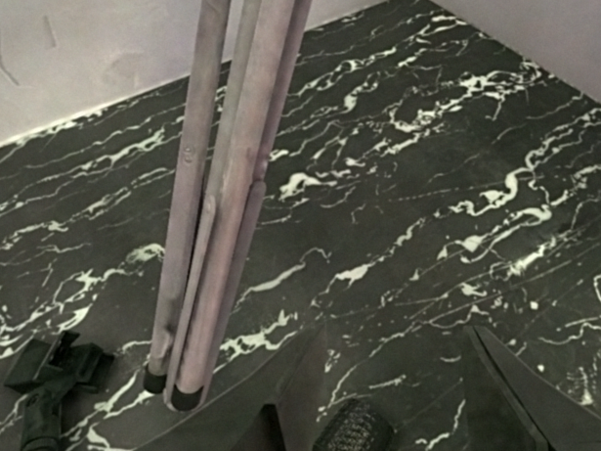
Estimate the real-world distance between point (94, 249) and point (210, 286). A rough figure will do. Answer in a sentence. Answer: The segment joining point (94, 249) and point (210, 286) has a length of 29 cm.
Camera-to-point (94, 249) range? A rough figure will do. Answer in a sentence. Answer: The image puts point (94, 249) at a depth of 55 cm.
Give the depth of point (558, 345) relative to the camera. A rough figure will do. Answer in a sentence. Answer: Point (558, 345) is at a depth of 41 cm.
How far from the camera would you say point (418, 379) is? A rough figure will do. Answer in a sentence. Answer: Relative to the camera, point (418, 379) sits at a depth of 41 cm.
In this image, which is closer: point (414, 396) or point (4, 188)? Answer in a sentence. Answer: In the depth comparison of point (414, 396) and point (4, 188), the closer one is point (414, 396).
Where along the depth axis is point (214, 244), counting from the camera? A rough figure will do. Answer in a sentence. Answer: The distance between the camera and point (214, 244) comes out to 28 cm.
